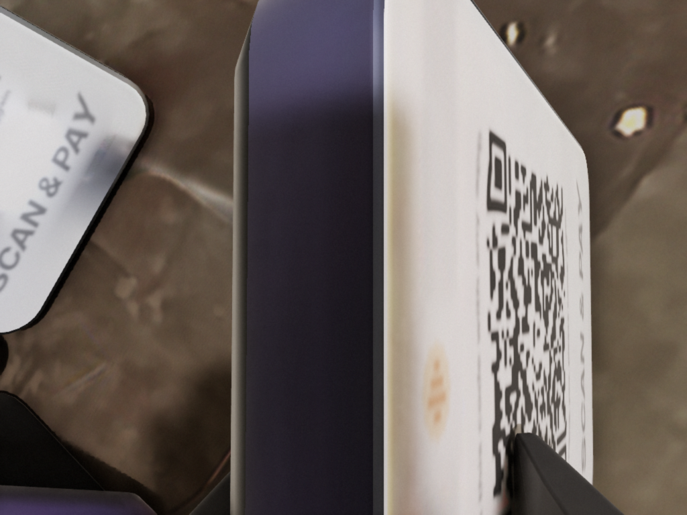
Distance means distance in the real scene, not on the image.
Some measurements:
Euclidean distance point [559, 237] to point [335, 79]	9.7 cm
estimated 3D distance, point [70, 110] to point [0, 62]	2.5 cm
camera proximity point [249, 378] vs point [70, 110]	point [249, 378]
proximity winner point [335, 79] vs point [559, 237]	point [335, 79]
